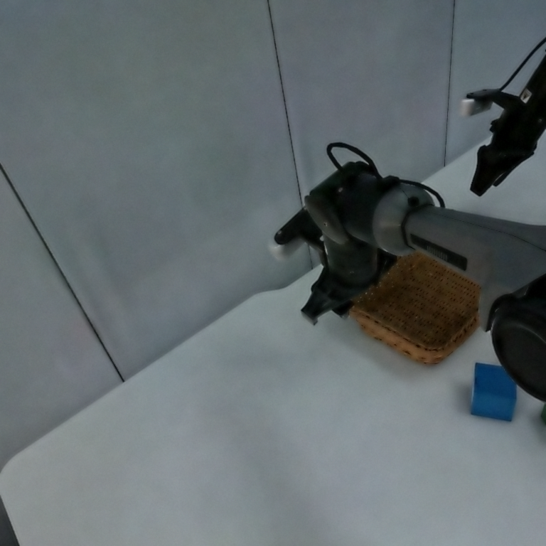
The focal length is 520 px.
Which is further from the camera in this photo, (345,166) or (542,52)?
(542,52)

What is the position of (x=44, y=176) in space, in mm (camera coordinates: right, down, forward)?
(-266, -112, 603)

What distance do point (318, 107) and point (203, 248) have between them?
0.29m

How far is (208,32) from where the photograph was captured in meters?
0.66

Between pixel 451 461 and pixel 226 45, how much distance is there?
60.7 cm

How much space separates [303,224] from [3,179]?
1.123 feet

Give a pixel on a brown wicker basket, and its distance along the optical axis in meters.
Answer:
(418, 348), 0.696 meters

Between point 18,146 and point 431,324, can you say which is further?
point 431,324

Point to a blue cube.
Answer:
(498, 402)

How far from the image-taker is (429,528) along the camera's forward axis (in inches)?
23.13

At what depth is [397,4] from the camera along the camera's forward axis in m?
0.84

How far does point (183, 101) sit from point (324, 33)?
257 millimetres

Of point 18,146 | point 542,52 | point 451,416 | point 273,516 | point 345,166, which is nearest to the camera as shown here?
point 345,166

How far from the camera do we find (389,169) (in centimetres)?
102.3

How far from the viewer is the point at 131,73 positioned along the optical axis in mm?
618

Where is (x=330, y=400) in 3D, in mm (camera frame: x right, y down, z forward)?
(82, 181, 736)

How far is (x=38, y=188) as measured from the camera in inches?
23.83

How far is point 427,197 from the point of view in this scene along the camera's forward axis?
408 millimetres

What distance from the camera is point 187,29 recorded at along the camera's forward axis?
2.101 ft
